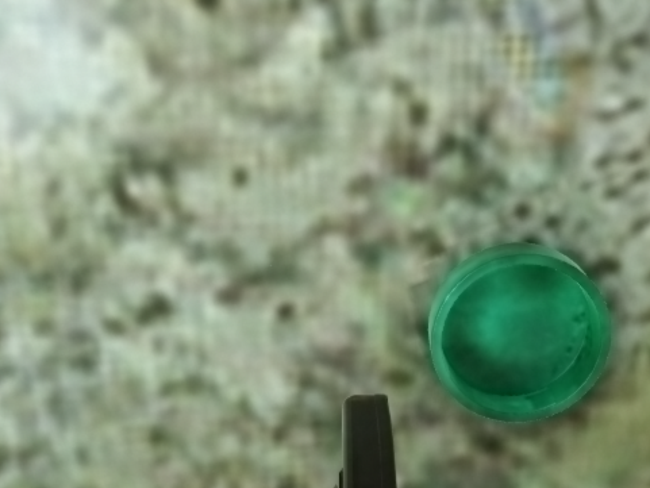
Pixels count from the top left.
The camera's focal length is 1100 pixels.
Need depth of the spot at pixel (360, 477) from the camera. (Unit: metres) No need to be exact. 0.13 metres
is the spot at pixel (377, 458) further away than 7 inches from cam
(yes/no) no
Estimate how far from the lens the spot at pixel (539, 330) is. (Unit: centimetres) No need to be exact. 21 centimetres
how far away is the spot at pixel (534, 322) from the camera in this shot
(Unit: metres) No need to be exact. 0.21 metres
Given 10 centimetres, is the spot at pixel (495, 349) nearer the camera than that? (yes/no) no
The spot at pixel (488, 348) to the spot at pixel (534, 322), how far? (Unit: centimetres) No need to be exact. 1 centimetre
